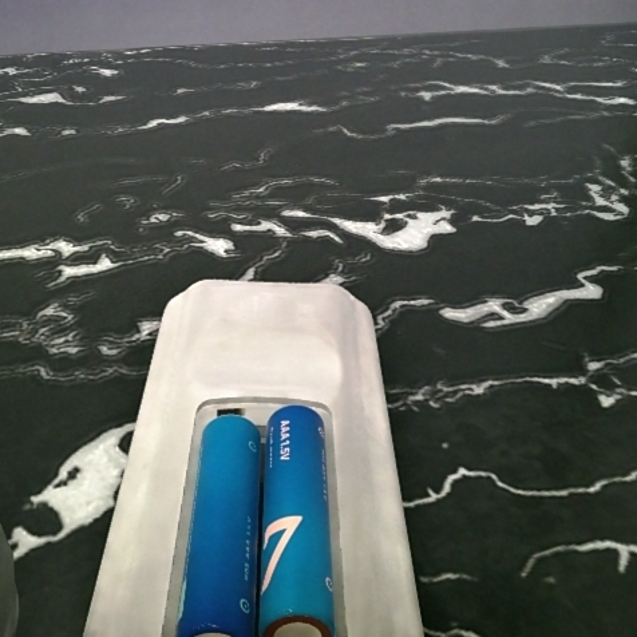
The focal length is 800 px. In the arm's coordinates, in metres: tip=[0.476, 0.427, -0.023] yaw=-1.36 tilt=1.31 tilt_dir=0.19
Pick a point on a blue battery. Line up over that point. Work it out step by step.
Blue battery: at (233, 463)
Spot straight below the gripper: (355, 614)
Error right in the picture ≈ -0.019 m
Error up in the picture ≈ 0.023 m
Picture right, in the arm's axes = (cos(yaw), sin(yaw)) = (cos(-1.36), sin(-1.36)) = (0.209, -0.978)
Picture up, in the arm's axes = (-sin(yaw), cos(yaw)) = (0.978, 0.209)
Move = error right · picture right + error up · picture up = -0.019 · (0.209, -0.978) + 0.023 · (0.978, 0.209) = (0.019, 0.023) m
Target = tip + move = (0.476, 0.427) + (0.019, 0.023) = (0.495, 0.450) m
Length of the move = √(0.019² + 0.023²) = 0.030 m
Lined up before the move (within 0.02 m)? 0.030 ≥ 0.02, so no
